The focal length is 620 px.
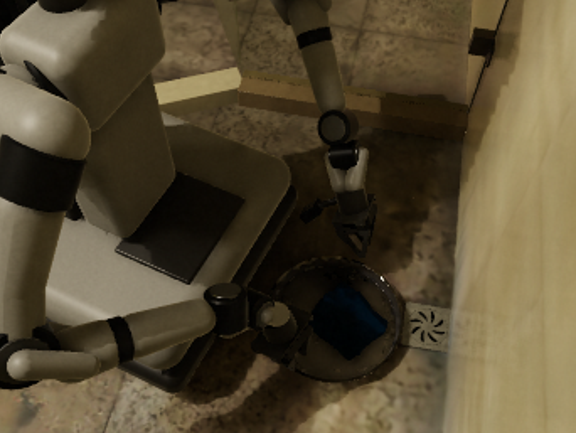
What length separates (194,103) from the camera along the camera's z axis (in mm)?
1512

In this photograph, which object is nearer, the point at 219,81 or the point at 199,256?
the point at 199,256

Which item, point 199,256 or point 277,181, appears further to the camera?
point 277,181

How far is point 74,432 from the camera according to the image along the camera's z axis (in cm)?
109.1

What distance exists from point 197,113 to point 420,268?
661 millimetres

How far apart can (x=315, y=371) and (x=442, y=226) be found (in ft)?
1.44

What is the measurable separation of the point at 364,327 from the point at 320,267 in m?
0.17

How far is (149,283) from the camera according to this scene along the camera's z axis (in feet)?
3.43

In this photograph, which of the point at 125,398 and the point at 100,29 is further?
the point at 125,398

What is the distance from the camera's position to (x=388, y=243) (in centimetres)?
131.8

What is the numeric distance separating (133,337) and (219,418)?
36.2 cm

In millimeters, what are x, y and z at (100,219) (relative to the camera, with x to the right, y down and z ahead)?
(-309, 7, 1041)

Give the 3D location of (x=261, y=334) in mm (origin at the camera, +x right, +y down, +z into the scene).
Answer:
(-44, 201, 1045)

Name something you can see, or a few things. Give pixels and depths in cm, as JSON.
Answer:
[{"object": "floor drain grate", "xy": [430, 332], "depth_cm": 120.1}, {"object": "round basin", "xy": [302, 288], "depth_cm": 125.1}, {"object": "blue cloth", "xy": [349, 320], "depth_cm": 120.1}]

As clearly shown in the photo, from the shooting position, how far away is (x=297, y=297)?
1240 millimetres

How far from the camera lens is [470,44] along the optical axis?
51.41 inches

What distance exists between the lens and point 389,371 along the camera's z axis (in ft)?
3.79

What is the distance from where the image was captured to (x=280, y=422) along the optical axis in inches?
43.18
